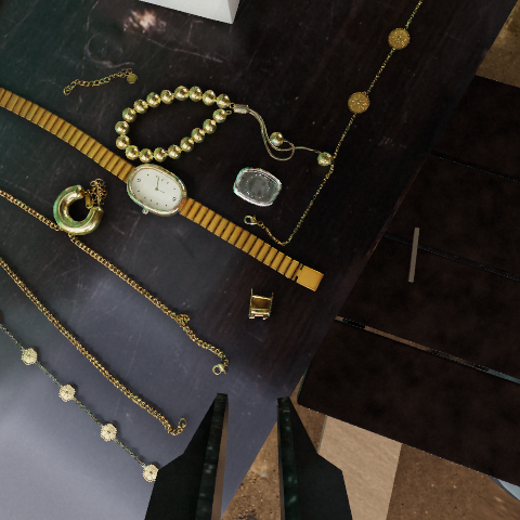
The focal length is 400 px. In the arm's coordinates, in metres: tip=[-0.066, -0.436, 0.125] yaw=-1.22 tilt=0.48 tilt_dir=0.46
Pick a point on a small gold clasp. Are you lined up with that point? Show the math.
Small gold clasp: pixel (265, 304)
Where the gripper would land: (262, 365)
Error right in the picture ≈ 0.001 m
Error up in the picture ≈ 0.029 m
Picture right, in the arm's axes = (cos(yaw), sin(yaw)) = (cos(-1.22), sin(-1.22)) = (0.344, -0.939)
Picture up, in the arm's axes = (-sin(yaw), cos(yaw)) = (0.939, 0.344)
Move = error right × picture right + error up × picture up = 0.001 × (0.344, -0.939) + 0.029 × (0.939, 0.344) = (0.028, 0.009) m
New position = tip + move = (-0.066, -0.436) + (0.028, 0.009) = (-0.038, -0.427) m
Length of the move = √(0.028² + 0.009²) = 0.029 m
Lined up (within 0.02 m)? 0.029 ≥ 0.02, so no
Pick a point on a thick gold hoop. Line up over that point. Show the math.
Thick gold hoop: pixel (66, 197)
Where the gripper would land: (262, 365)
Error right in the picture ≈ -0.099 m
Error up in the picture ≈ 0.082 m
Picture right, in the arm's axes = (cos(yaw), sin(yaw)) = (cos(-1.22), sin(-1.22)) = (0.344, -0.939)
Picture up, in the arm's axes = (-sin(yaw), cos(yaw)) = (0.939, 0.344)
Move = error right × picture right + error up × picture up = -0.099 × (0.344, -0.939) + 0.082 × (0.939, 0.344) = (0.043, 0.121) m
New position = tip + move = (-0.066, -0.436) + (0.043, 0.121) = (-0.023, -0.315) m
Length of the move = √(0.043² + 0.121²) = 0.128 m
Lined up already (within 0.02 m)? 0.128 ≥ 0.02, so no
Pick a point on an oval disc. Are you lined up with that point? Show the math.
Oval disc: pixel (257, 182)
Where the gripper would land: (262, 365)
Error right in the picture ≈ -0.003 m
Error up in the picture ≈ 0.091 m
Picture right, in the arm's axes = (cos(yaw), sin(yaw)) = (cos(-1.22), sin(-1.22)) = (0.344, -0.939)
Picture up, in the arm's axes = (-sin(yaw), cos(yaw)) = (0.939, 0.344)
Move = error right × picture right + error up × picture up = -0.003 × (0.344, -0.939) + 0.091 × (0.939, 0.344) = (0.084, 0.034) m
New position = tip + move = (-0.066, -0.436) + (0.084, 0.034) = (0.018, -0.402) m
Length of the move = √(0.084² + 0.034²) = 0.091 m
Lined up (within 0.02 m)? 0.091 ≥ 0.02, so no
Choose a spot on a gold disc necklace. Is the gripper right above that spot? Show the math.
Gold disc necklace: pixel (398, 39)
Where the gripper would land: (262, 365)
Error right in the picture ≈ 0.068 m
Error up in the picture ≈ 0.163 m
Picture right, in the arm's axes = (cos(yaw), sin(yaw)) = (cos(-1.22), sin(-1.22)) = (0.344, -0.939)
Picture up, in the arm's axes = (-sin(yaw), cos(yaw)) = (0.939, 0.344)
Move = error right × picture right + error up × picture up = 0.068 × (0.344, -0.939) + 0.163 × (0.939, 0.344) = (0.176, -0.008) m
New position = tip + move = (-0.066, -0.436) + (0.176, -0.008) = (0.110, -0.444) m
Length of the move = √(0.176² + (-0.008)²) = 0.176 m
Lined up (within 0.02 m)? 0.176 ≥ 0.02, so no
